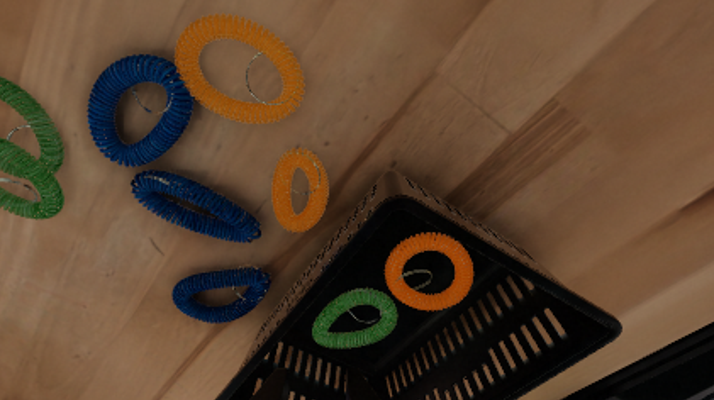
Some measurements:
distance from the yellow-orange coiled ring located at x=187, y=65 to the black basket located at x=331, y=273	0.098 m
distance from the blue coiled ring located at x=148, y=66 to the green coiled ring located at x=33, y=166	0.072 m
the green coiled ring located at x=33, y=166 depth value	0.162 m
